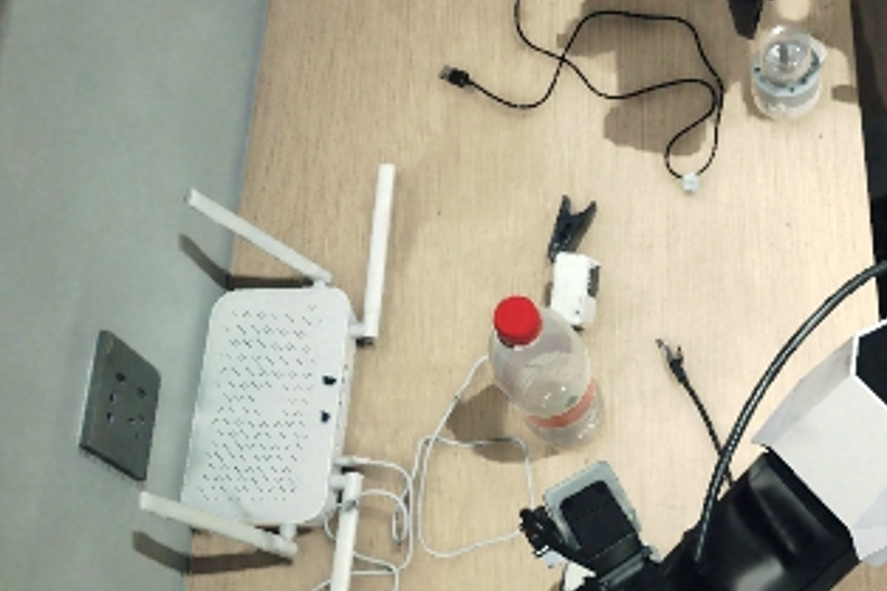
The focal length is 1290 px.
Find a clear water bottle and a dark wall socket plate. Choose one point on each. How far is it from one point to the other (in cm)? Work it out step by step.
Clear water bottle: at (572, 414), depth ≈ 93.7 cm
Dark wall socket plate: at (125, 374), depth ≈ 92.9 cm
Offset in the image plane ≈ 32.2 cm
Depth offset = 93.7 − 92.9 = 0.8 cm
Straight-line distance = √(offset in the image plane² + depth offset²) = √(32.2² + 0.8²) = 32.2 cm
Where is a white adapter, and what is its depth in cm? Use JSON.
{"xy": [577, 284], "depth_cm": 101.7}
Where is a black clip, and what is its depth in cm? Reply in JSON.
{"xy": [577, 224], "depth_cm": 107.3}
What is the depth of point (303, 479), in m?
1.001
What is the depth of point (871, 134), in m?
1.646
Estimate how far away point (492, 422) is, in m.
1.035
